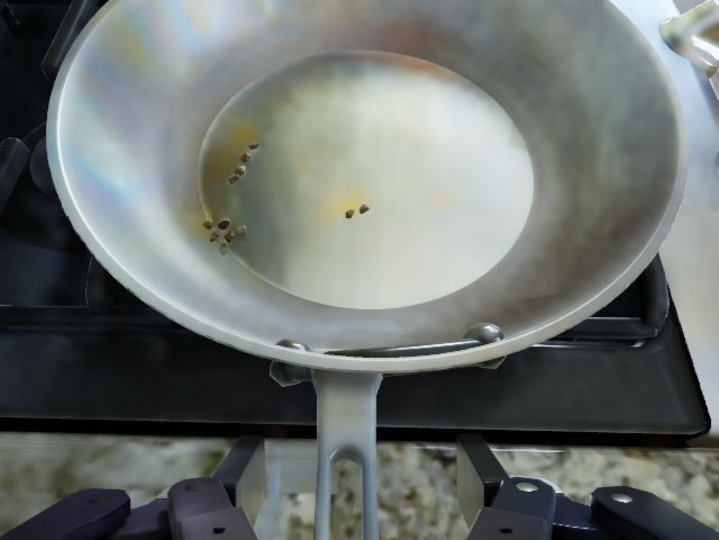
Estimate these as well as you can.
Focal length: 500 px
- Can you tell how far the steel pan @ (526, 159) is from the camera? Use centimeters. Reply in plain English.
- I'd say 26.6 cm.
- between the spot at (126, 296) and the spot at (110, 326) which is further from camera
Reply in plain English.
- It would be the spot at (126, 296).
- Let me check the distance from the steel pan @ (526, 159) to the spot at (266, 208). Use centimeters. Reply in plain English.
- roughly 14.0 cm
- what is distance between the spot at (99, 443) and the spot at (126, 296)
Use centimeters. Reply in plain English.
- About 8.5 cm, straight-line.
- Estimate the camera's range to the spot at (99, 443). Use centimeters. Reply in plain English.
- It's about 21.5 cm away.
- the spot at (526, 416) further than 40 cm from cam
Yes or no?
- no
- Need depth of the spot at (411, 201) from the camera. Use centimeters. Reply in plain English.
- 24.9 cm from the camera.
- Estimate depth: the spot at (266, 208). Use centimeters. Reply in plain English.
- It's about 24.4 cm away.
